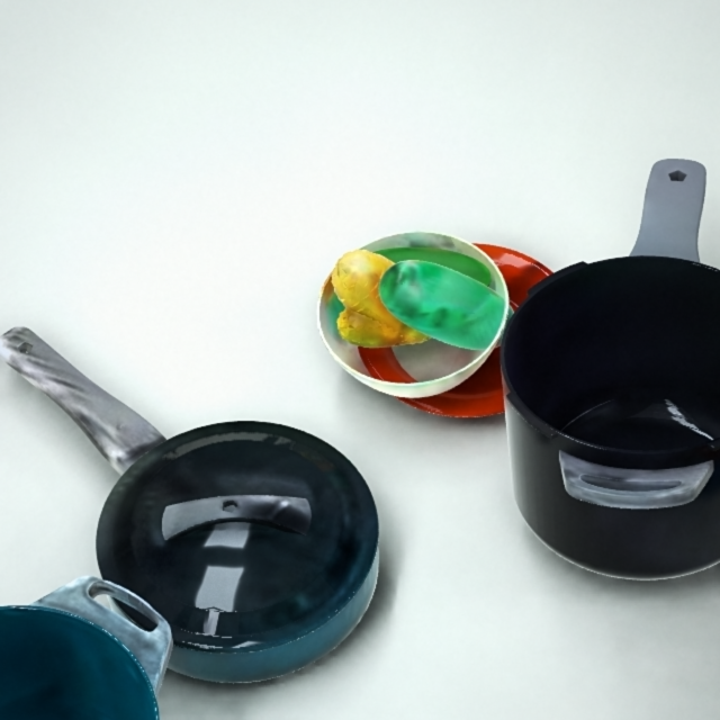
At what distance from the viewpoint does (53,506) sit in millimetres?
1125

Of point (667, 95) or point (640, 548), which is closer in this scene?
point (640, 548)

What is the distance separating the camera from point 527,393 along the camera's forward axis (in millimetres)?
1102

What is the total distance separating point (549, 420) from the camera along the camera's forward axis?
112.6 centimetres

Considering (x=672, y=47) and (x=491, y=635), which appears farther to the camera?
(x=672, y=47)

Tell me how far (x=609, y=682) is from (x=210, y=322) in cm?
25.2

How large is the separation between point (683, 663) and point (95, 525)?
249 millimetres

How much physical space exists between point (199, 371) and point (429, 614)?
162mm

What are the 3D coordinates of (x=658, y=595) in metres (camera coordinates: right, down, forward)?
(0.120, 0.095, 1.082)

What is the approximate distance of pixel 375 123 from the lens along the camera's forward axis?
1.257 meters

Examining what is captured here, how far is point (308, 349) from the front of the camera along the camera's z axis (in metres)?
1.172

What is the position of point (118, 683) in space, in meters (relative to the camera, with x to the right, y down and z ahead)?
(-0.090, 0.121, 1.006)

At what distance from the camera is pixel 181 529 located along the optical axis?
106.3 centimetres

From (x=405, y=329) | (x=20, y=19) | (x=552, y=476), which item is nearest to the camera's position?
(x=552, y=476)

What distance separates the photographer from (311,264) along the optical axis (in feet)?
3.947

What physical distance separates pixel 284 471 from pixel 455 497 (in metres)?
0.079

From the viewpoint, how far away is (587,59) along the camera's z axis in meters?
1.277
